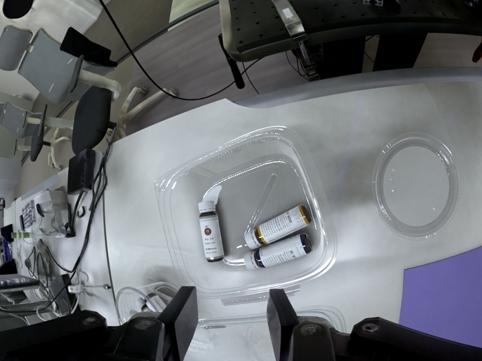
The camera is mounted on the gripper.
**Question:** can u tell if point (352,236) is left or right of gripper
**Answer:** To bring the tool in line with point (352,236), nudge it right.

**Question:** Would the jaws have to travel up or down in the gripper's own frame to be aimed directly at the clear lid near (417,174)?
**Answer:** For pointing at the clear lid near (417,174), the required vertical shift in gripper coordinates is up.

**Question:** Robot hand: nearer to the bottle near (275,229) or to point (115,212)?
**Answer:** Measured against the bottle near (275,229) and point (115,212), the gripper tips sit closer to the bottle near (275,229).

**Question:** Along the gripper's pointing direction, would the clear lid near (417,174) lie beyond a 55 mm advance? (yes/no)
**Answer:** yes

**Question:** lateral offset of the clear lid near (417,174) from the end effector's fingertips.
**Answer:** Measured sideways from the fingers, the position of the clear lid near (417,174) is 209 mm right.

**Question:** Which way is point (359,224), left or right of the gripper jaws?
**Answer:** To bring the tool in line with point (359,224), nudge it right.

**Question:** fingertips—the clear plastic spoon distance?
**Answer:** From the end effector fingertips to the clear plastic spoon it is 171 mm.

